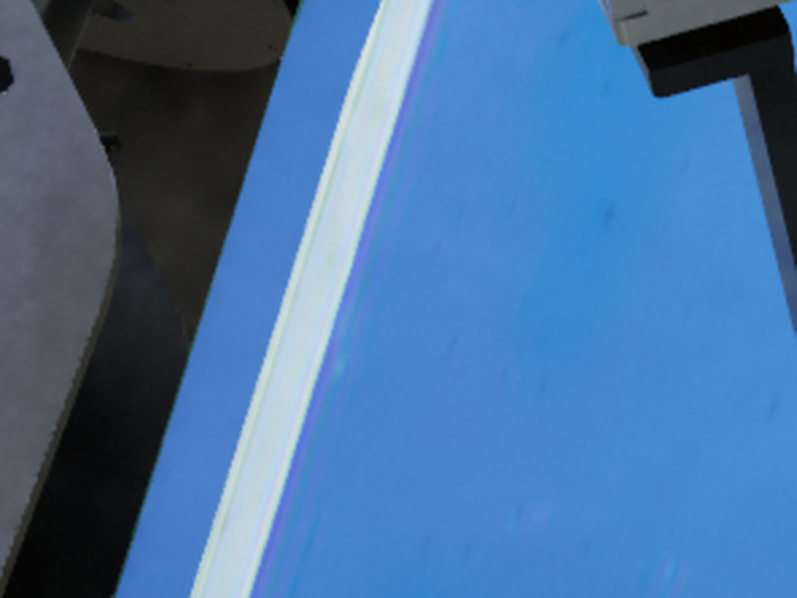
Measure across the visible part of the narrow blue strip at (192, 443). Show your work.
Actual size ≈ 1.5 cm
Edge pixels: (167, 435), (234, 457)
Apparent size = √((234 − 167)² + (457 − 435)²) = 71 px
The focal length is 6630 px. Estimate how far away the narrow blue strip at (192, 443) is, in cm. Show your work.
Distance = focal length × actual size / apparent size = 6630 × 1.5 / 71 = 140.1 cm
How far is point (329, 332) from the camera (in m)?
1.372
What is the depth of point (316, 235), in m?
1.378
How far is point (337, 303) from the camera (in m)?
1.373
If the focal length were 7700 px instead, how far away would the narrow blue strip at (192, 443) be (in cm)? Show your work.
Distance = focal length × actual size / apparent size = 7700 × 1.5 / 71 = 162.7 cm
